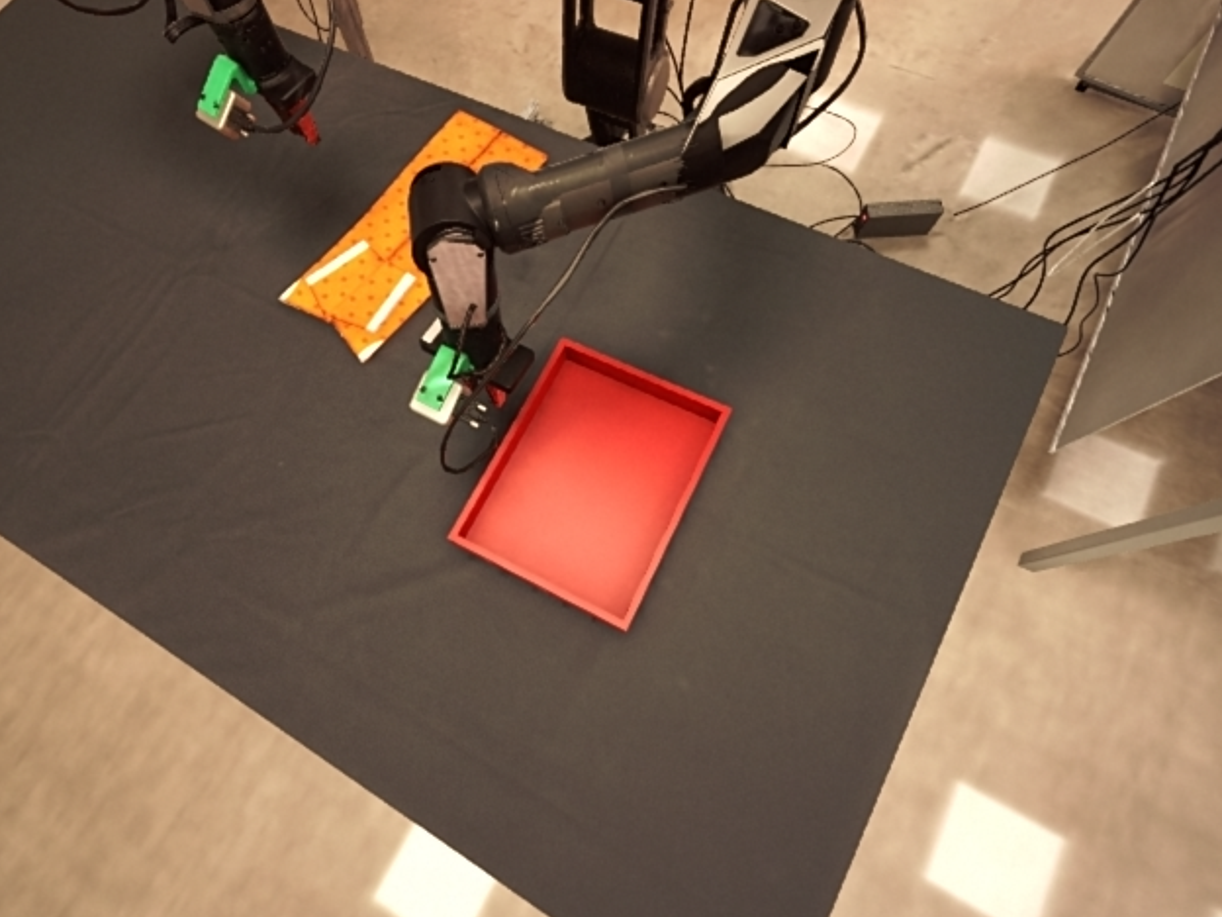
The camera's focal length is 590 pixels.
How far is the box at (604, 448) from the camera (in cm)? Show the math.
True span ≈ 28.9 cm
Edge pixels: (536, 585), (643, 372)
Span in the image = √((643 − 536)² + (585 − 372)²) = 238 px
Depth = focal length × true span ÷ span in the image = 590 × 28.9 ÷ 238 = 71.6 cm
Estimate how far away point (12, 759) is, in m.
1.54
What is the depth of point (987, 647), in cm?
144.6
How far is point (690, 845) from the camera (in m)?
0.60
